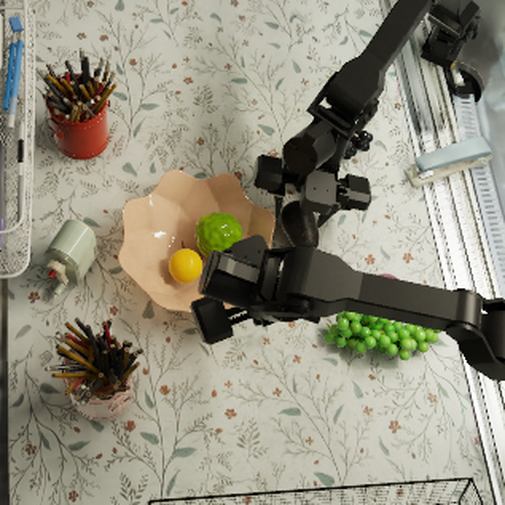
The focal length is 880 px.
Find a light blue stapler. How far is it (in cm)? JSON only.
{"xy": [472, 155], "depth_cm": 151.0}
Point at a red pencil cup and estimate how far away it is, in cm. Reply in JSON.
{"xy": [74, 137], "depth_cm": 142.1}
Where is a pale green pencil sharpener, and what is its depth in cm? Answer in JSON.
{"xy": [67, 242], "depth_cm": 132.1}
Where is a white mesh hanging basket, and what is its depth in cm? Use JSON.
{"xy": [26, 8], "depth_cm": 105.2}
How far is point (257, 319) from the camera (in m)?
1.15
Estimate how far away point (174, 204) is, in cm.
143.1
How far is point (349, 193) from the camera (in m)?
1.31
